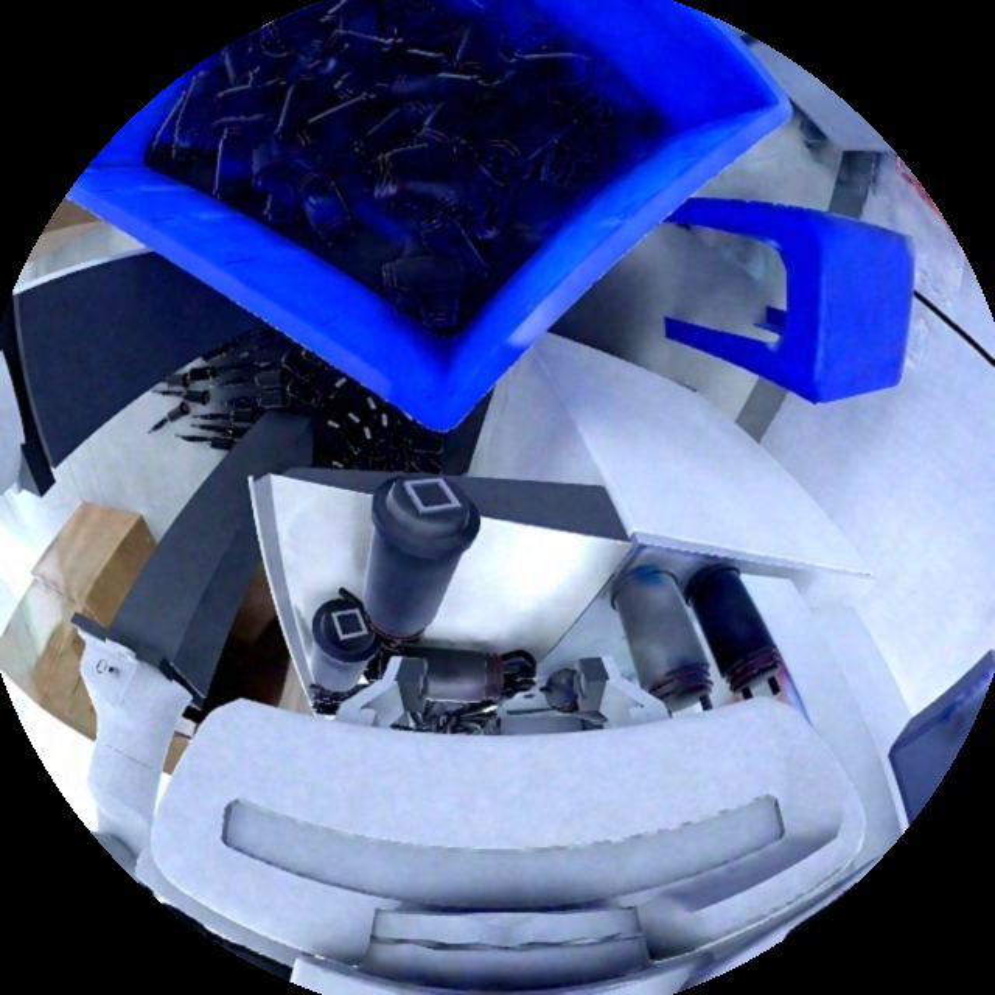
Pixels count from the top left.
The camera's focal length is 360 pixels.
Question: 6 centimetres wide hole, the dark cylinder located at (x=443, y=526) pass or not
Answer: yes

Question: Determine the distance from the dark cylinder located at (x=443, y=526) to the blue plastic stool located at (x=862, y=345). A rough figure will do. Don't use digits.
Answer: sixty-four centimetres

Question: Of the blue plastic stool located at (x=862, y=345) and the dark cylinder located at (x=443, y=526), which lies nearer to the camera?
Answer: the dark cylinder

